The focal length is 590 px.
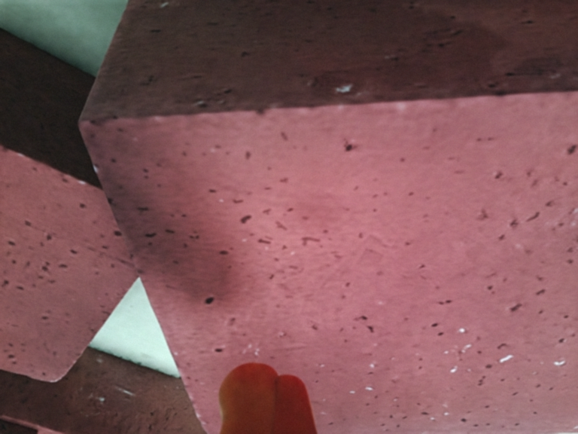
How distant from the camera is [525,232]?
0.112 meters

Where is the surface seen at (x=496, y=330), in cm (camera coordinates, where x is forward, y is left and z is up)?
(13.5, -4.8, -2.6)

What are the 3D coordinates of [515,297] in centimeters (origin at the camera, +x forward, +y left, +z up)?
(12.6, -4.9, -1.7)

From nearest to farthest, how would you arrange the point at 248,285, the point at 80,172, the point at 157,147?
the point at 157,147, the point at 248,285, the point at 80,172

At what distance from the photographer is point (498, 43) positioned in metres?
0.101

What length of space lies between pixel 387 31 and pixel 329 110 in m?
0.026

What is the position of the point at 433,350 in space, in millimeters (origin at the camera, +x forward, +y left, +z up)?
(141, -35, -32)

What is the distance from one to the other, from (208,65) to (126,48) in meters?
0.019

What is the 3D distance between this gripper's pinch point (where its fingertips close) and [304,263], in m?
0.029

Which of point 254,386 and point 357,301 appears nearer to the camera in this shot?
point 254,386

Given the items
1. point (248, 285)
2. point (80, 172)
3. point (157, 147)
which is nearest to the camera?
point (157, 147)

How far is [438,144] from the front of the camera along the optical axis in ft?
0.319

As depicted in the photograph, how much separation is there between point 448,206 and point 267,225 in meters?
0.034

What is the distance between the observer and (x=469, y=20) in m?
0.108

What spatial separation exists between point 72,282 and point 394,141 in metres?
0.144

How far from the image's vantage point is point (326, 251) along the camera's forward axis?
0.116 m

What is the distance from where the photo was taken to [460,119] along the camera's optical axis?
94 millimetres

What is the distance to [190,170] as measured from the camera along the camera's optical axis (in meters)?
0.101

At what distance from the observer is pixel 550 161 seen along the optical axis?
0.100 m

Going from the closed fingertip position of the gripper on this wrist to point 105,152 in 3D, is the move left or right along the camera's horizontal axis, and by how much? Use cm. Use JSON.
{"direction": "left", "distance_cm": 2.7}

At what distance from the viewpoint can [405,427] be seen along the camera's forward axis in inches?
6.68

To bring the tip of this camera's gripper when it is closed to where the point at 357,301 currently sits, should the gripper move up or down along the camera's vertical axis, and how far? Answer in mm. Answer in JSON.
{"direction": "up", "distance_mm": 19}

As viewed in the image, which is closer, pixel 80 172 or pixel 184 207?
pixel 184 207

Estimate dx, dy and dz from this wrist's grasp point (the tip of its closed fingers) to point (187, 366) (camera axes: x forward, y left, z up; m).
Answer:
(0.028, 0.022, 0.000)

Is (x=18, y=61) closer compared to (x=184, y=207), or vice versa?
(x=184, y=207)

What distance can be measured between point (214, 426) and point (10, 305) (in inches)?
3.67
